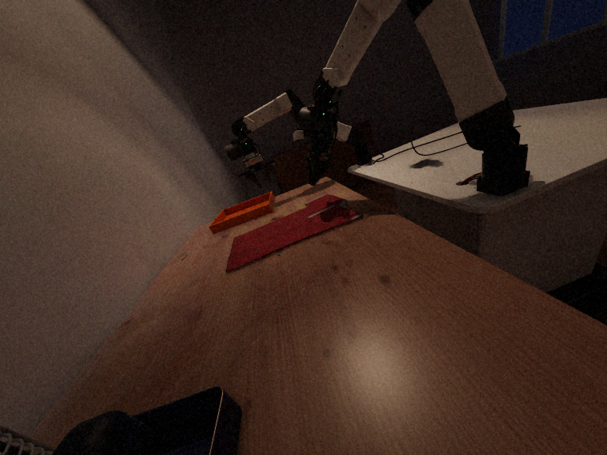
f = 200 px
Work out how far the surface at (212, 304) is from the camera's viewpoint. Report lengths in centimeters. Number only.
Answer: 43.5
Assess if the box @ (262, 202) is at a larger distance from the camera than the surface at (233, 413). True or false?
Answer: True.
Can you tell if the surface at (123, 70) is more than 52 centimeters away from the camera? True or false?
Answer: True.
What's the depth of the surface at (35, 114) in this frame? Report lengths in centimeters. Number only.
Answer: 52.6
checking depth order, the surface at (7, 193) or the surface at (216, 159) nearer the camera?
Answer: surface at (7, 193)
